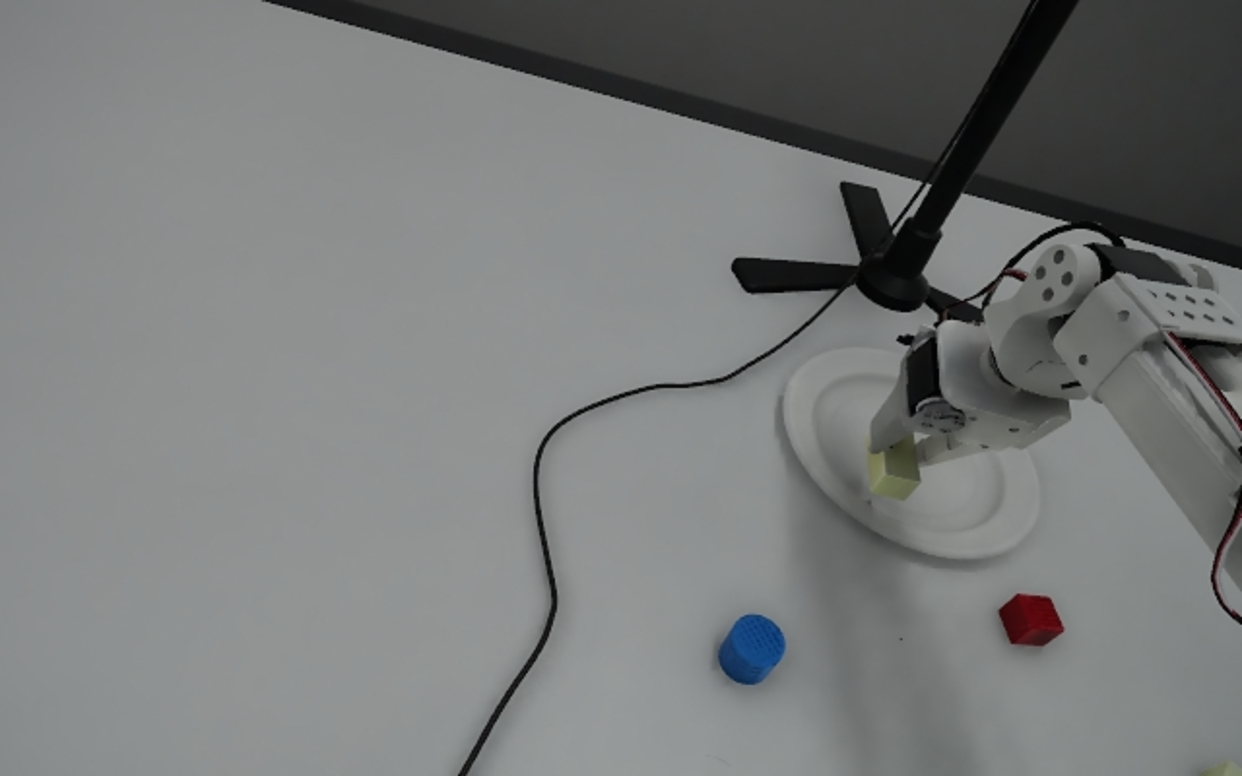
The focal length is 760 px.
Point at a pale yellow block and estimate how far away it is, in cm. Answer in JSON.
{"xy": [905, 476], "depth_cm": 40.4}
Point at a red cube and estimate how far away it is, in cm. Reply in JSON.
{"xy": [1035, 612], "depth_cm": 40.4}
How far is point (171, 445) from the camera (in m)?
0.386
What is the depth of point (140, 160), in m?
0.535
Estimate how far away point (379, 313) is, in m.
0.482
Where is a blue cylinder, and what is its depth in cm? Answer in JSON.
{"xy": [761, 637], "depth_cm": 35.8}
